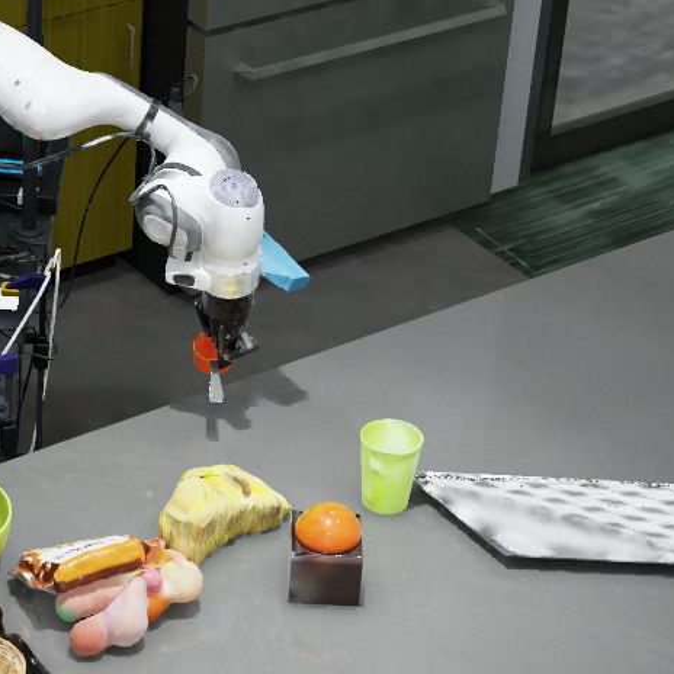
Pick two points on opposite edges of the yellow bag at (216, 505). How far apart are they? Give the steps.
Real size ≈ 11.2 cm
Opposite edges: (197, 467), (232, 537)
Size in the image = √((232 − 197)² + (537 − 467)²) = 78 px
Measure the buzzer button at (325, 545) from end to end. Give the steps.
Real size ≈ 13.5 cm
Opposite edges: (323, 604), (328, 502)
Size in the image = √((328 − 323)² + (604 − 502)²) = 102 px
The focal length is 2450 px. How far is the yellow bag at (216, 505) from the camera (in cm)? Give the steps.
Distance = focal length × real size / size in the image = 2450 × 11.2 / 78 = 351.8 cm
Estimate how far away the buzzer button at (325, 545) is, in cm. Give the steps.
Distance = focal length × real size / size in the image = 2450 × 13.5 / 102 = 324.3 cm
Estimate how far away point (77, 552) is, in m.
3.162
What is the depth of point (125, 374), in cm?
536.1
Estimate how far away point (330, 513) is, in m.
3.227
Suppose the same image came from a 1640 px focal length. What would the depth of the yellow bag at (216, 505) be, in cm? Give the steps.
Distance = focal length × real size / size in the image = 1640 × 11.2 / 78 = 235.5 cm
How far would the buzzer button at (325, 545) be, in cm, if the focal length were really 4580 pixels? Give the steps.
Distance = focal length × real size / size in the image = 4580 × 13.5 / 102 = 606.2 cm
